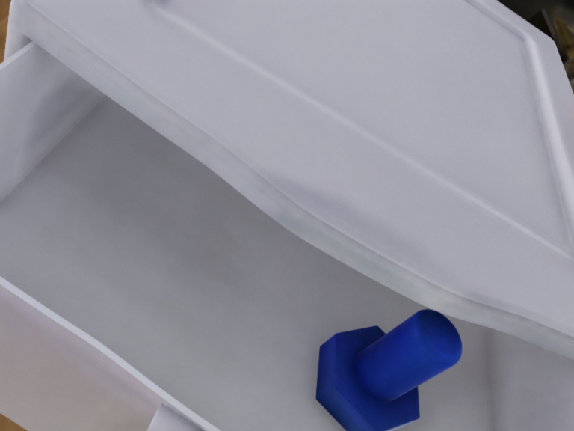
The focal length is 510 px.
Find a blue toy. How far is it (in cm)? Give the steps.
Location: (353, 369)
Endpoints: (316, 395), (461, 355)
Size in the image = √((461 − 316)² + (395 − 355)²) = 150 px
Actual size ≈ 6.1 cm
Distance from the camera = focal length × actual size ÷ size in the image = 510 × 6.1 ÷ 150 = 20.7 cm
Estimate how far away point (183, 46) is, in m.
0.173
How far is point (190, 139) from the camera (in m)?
0.156
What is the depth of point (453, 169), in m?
0.218
